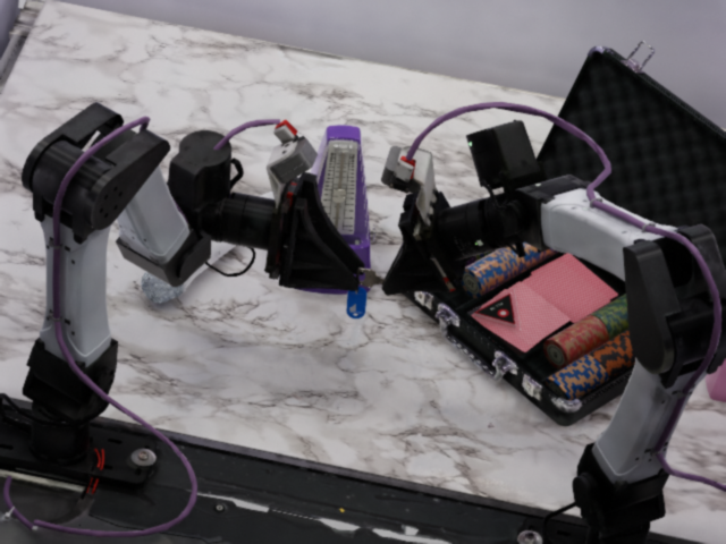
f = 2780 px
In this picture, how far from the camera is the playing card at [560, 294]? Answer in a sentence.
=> Seen from the camera, the playing card at [560, 294] lies at a depth of 3.24 m.
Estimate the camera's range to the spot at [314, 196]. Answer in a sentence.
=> Measured from the camera, the spot at [314, 196] is 3.05 m away.
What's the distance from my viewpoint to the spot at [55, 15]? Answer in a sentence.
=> The distance between the lens and the spot at [55, 15] is 3.58 m.
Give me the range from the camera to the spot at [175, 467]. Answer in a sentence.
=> Seen from the camera, the spot at [175, 467] lies at a depth of 3.02 m.
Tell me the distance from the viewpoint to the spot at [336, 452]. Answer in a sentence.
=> The camera sees the spot at [336, 452] at a depth of 3.07 m.
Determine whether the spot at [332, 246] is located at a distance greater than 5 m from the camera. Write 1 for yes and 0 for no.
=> 0
